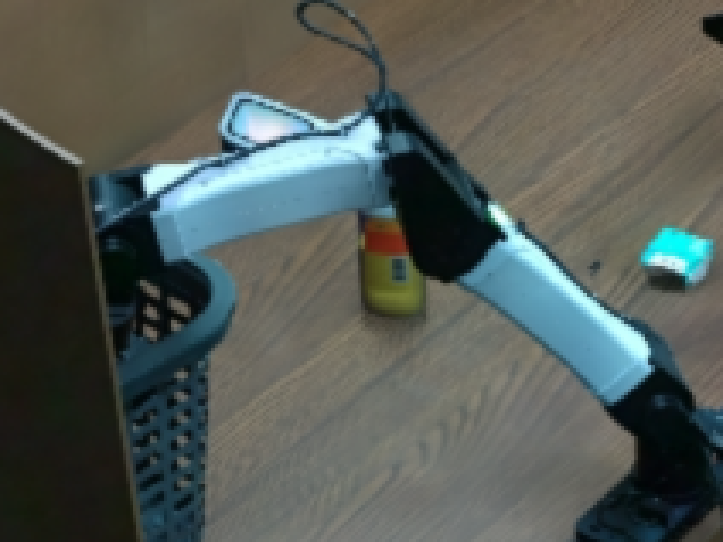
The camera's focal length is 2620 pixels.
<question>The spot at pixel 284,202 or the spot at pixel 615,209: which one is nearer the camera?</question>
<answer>the spot at pixel 284,202</answer>
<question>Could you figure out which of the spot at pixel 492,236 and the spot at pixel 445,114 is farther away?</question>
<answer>the spot at pixel 445,114</answer>
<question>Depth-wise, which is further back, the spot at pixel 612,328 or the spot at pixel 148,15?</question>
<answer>the spot at pixel 148,15</answer>
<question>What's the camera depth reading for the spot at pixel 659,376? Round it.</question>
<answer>7 feet</answer>
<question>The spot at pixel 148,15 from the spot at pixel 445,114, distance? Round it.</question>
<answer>1 foot</answer>
